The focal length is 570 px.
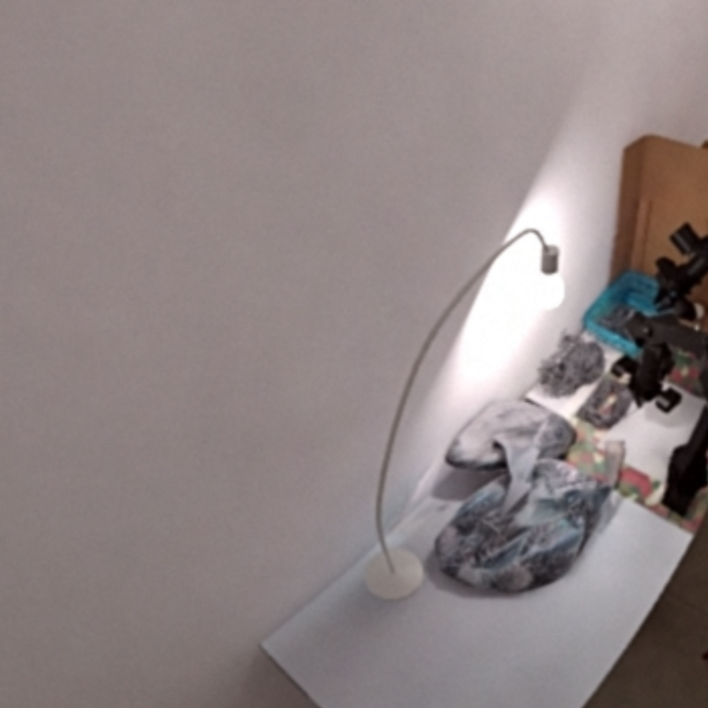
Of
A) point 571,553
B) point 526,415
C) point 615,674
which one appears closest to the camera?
point 571,553

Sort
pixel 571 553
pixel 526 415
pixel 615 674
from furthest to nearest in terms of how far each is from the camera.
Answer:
pixel 615 674 → pixel 526 415 → pixel 571 553

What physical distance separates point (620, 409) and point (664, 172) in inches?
26.52

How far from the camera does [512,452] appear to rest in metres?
1.152

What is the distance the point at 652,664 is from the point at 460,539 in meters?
1.018

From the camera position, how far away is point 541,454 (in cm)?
118.6

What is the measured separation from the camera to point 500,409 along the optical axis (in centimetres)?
125.3

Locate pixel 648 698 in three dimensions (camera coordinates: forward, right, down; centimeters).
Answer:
(138.3, 88.7, 110.0)

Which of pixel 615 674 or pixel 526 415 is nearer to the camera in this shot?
pixel 526 415

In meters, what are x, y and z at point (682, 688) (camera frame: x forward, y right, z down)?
(1.371, 1.004, 1.088)

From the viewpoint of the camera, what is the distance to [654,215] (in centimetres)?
148.0

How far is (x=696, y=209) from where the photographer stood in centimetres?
135.7

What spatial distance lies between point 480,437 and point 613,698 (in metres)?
1.057

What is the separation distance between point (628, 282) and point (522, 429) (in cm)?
73.9

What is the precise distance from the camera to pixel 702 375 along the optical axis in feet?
2.932

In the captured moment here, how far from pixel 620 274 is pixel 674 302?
37.4 cm

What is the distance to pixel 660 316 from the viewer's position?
108.3cm

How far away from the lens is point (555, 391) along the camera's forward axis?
1.410 meters

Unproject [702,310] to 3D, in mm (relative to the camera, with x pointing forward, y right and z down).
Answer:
(1480, 1043, -96)

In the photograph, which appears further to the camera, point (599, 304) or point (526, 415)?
point (599, 304)

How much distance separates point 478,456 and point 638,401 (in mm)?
427

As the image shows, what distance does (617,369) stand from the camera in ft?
4.090
